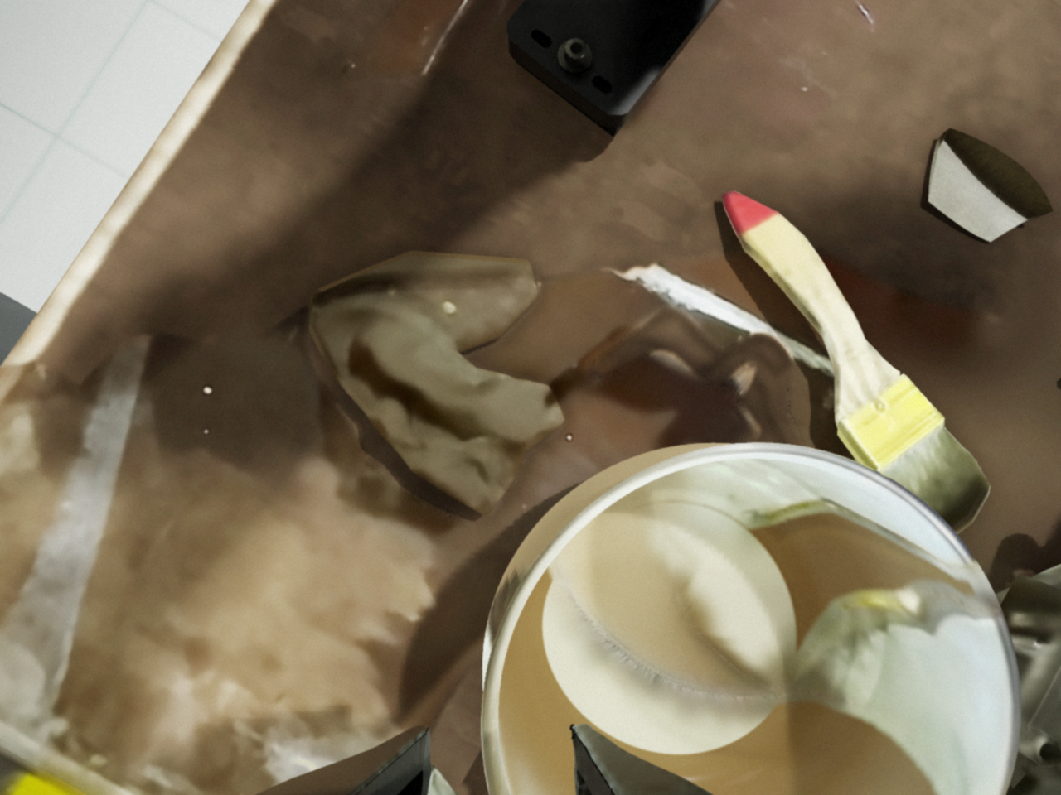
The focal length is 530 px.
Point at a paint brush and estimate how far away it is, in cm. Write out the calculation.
Location: (890, 424)
Edges: (725, 211), (967, 526)
Apparent size = √((967 - 725)² + (526 - 211)²) = 397 px
Actual size ≈ 19.3 cm
Distance = focal length × actual size / apparent size = 530 × 19.3 / 397 = 25.8 cm
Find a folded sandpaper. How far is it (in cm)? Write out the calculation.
Location: (975, 190)
Edges: (933, 156), (1028, 220)
Apparent size = √((1028 - 933)² + (220 - 156)²) = 115 px
Actual size ≈ 5.9 cm
Distance = focal length × actual size / apparent size = 530 × 5.9 / 115 = 27.2 cm
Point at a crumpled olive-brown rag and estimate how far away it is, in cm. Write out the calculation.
Location: (432, 308)
Edges: (401, 254), (504, 494)
Apparent size = √((504 - 401)² + (494 - 254)²) = 261 px
Actual size ≈ 12.5 cm
Distance = focal length × actual size / apparent size = 530 × 12.5 / 261 = 25.4 cm
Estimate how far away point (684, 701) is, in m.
0.257
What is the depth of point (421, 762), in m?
0.141
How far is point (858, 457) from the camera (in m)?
0.253
